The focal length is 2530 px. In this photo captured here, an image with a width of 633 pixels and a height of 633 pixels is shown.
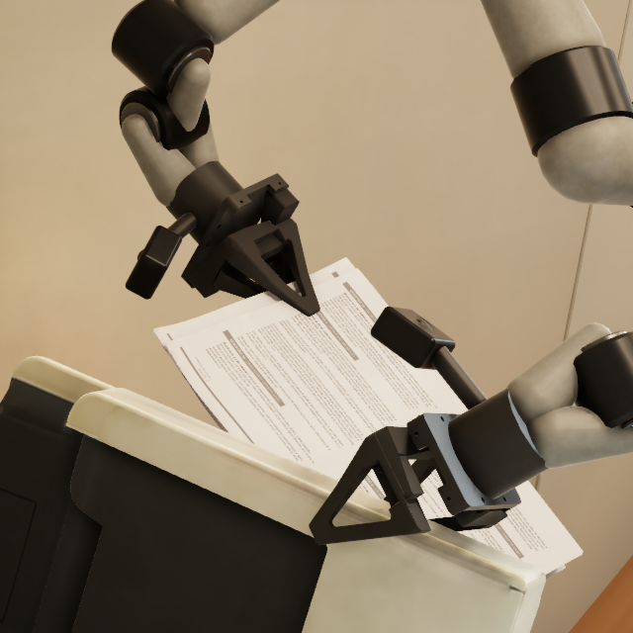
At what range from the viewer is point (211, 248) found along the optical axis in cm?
199.4

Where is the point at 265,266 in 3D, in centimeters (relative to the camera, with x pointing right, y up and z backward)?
(-4.0, 3.9, -197.7)

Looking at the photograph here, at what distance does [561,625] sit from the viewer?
3.554 meters

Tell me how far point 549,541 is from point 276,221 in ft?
1.084

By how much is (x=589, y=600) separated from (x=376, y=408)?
1764 millimetres

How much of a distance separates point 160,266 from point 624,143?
37.4 cm

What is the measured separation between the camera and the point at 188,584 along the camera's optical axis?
1695 mm

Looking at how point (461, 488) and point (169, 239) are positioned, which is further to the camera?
point (169, 239)

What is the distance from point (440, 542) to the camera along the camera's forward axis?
1598 millimetres

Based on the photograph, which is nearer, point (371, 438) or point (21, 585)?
point (371, 438)

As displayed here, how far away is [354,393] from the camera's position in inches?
76.84

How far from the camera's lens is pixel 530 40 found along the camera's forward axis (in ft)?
6.559

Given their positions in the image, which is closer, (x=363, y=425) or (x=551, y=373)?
(x=551, y=373)

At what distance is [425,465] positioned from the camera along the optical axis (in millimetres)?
1659

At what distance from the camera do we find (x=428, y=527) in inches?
61.02

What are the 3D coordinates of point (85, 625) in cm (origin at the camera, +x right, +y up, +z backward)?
(-15.7, -21.0, -172.2)

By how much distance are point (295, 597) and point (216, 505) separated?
81mm
